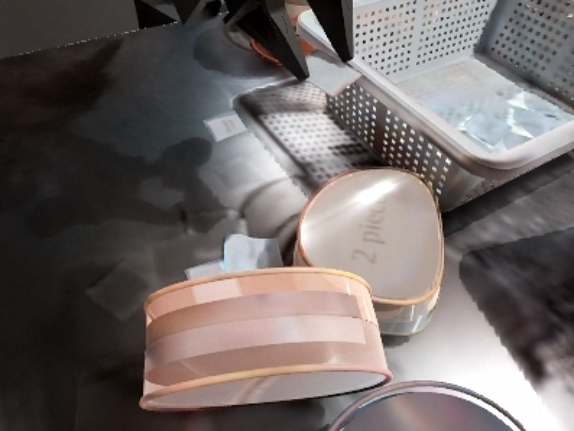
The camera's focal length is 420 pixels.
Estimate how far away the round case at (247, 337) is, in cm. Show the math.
True size ≈ 14.9 cm
Opposite edges: (146, 347), (378, 326)
Apparent size = √((378 − 146)² + (347 − 326)²) = 233 px
Distance from the camera = focal length × true size / apparent size = 420 × 14.9 / 233 = 26.9 cm
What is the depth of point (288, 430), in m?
0.330
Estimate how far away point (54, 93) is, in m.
0.602
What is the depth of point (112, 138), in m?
0.544
